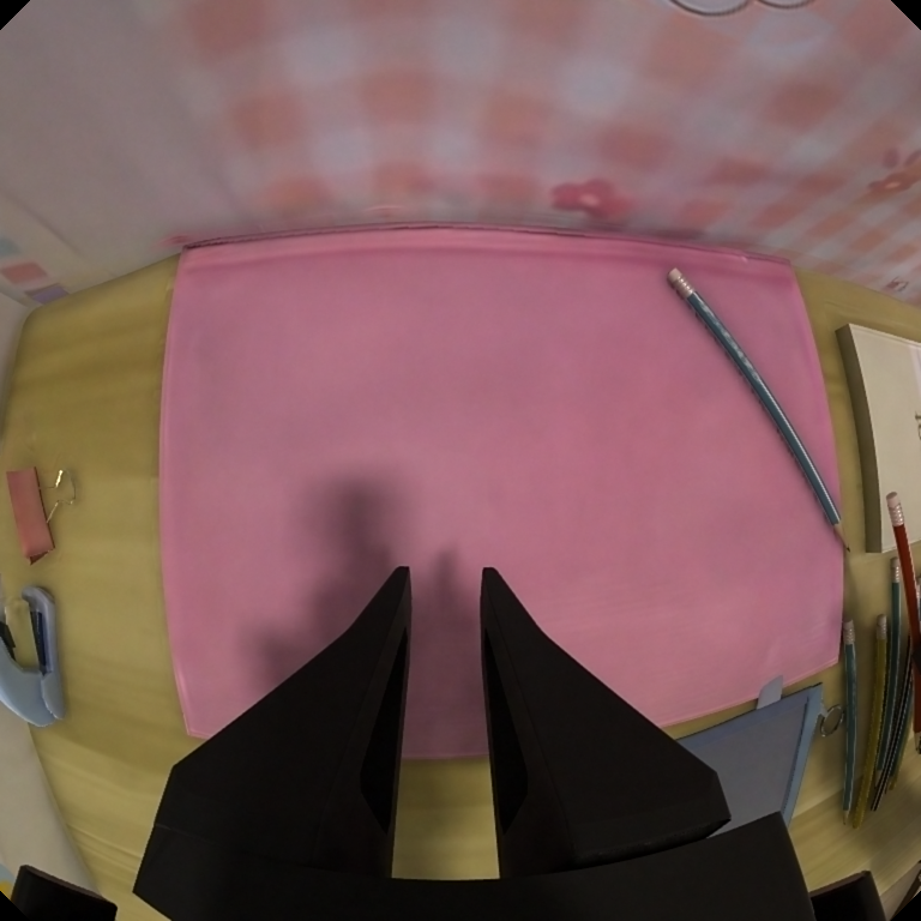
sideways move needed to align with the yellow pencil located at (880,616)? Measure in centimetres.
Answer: right 25.8 cm
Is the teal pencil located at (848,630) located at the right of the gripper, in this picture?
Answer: yes
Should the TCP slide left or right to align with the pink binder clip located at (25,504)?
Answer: left
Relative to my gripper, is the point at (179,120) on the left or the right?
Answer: left
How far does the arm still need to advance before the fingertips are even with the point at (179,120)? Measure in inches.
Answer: 2.7 in
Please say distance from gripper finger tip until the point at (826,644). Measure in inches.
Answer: 8.7 in
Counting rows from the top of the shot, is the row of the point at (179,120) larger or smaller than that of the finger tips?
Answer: smaller
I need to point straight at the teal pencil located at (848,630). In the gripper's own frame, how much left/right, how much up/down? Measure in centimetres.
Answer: right 22.0 cm / down 8.0 cm
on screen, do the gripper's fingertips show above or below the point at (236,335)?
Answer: below
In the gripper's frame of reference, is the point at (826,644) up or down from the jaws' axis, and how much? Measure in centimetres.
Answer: down 8.6 cm
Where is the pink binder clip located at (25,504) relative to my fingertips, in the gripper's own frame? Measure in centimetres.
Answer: left 23.1 cm / down 1.4 cm / forward 4.5 cm
